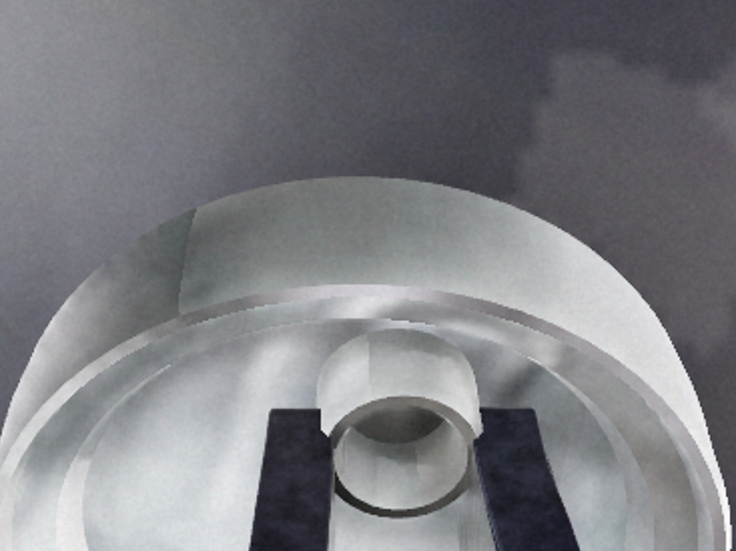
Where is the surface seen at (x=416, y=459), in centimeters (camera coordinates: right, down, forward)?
(0.6, 2.1, 10.2)

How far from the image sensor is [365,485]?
0.097 m

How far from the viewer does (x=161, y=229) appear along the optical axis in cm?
10.1

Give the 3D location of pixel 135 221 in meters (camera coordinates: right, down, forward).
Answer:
(-0.044, -0.010, 0.164)

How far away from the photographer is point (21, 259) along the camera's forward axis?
16.7 cm

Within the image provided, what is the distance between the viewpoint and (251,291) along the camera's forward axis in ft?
0.278

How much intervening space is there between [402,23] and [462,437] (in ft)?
0.272

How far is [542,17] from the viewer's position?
149mm

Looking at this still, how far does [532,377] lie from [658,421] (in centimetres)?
1.4

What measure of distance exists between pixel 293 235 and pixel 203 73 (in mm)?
72

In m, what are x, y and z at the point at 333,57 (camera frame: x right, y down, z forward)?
(-0.006, -0.038, 0.151)

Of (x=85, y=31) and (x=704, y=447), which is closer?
(x=704, y=447)

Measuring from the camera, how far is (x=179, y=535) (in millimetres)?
114

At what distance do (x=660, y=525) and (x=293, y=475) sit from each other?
0.049 metres

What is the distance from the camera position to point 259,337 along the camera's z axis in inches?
3.88

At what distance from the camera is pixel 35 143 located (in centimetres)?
15.6

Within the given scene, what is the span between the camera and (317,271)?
0.279 ft

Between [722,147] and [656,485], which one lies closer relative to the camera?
[656,485]

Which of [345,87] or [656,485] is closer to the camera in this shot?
[656,485]

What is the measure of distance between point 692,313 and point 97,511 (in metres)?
0.123
